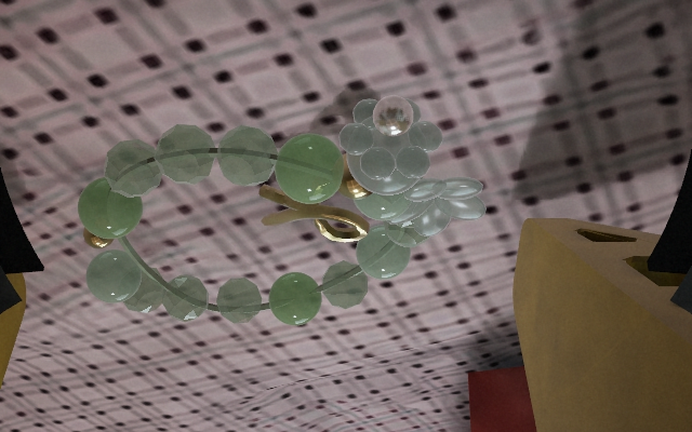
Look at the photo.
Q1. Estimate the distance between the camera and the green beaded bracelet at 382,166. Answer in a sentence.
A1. The green beaded bracelet at 382,166 sits about 0.081m away.

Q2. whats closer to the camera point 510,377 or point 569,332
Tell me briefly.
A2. Point 569,332, I think.

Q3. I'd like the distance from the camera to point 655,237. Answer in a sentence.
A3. I'd estimate 0.088m.

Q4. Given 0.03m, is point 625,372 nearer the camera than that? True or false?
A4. false

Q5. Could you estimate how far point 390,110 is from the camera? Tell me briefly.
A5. 0.081m, roughly.

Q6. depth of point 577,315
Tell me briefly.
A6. Somewhere near 0.080m.

